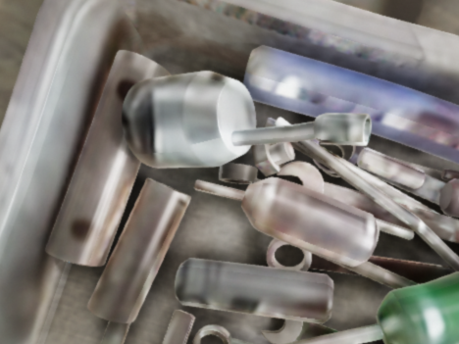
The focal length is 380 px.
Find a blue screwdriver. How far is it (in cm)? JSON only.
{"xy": [453, 132], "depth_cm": 14.8}
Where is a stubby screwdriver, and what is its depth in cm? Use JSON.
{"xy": [293, 223], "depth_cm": 13.5}
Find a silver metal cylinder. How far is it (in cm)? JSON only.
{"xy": [196, 125], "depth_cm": 13.0}
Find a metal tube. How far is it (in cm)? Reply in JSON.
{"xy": [108, 172], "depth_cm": 15.3}
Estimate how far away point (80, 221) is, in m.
0.151
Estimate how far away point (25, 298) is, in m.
0.157
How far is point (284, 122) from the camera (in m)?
0.151
